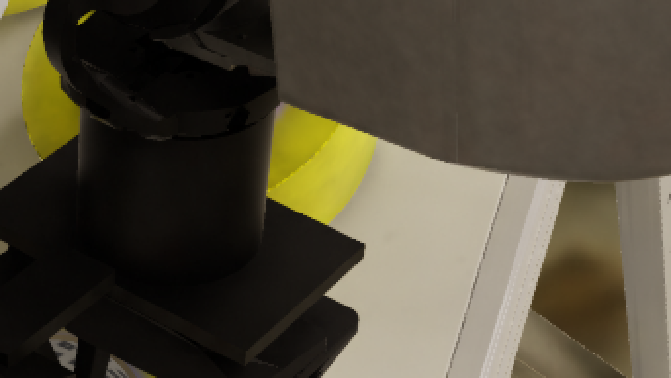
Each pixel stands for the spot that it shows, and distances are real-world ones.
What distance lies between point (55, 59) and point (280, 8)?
2.95 inches

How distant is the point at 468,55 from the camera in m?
0.498

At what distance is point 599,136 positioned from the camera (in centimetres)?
49.2

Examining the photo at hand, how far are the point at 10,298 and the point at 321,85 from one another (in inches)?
4.60

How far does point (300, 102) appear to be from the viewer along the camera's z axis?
544 millimetres

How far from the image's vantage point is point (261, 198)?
62.5 cm

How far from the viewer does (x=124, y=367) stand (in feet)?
2.428

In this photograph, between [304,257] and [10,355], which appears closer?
[10,355]

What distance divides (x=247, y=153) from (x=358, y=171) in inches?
8.28

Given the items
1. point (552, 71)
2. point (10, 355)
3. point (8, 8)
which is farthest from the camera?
point (8, 8)

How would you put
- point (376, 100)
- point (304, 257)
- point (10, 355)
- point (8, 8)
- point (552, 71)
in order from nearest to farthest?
point (552, 71), point (376, 100), point (10, 355), point (304, 257), point (8, 8)

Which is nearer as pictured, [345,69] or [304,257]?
[345,69]

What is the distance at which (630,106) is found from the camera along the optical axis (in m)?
0.484

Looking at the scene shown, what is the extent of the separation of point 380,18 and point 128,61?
112 millimetres

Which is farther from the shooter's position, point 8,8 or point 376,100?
point 8,8

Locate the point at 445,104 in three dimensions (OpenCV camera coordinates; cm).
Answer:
(2.7, -2.0, 50.9)

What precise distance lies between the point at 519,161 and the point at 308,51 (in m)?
0.065

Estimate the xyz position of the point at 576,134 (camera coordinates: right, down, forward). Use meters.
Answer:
(0.057, -0.013, 0.494)

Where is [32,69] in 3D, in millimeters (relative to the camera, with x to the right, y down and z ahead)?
(-117, -46, 812)

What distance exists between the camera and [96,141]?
0.603 metres

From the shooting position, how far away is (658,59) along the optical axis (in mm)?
474

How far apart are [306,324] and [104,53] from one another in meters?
0.110

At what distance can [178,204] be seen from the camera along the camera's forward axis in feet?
1.979
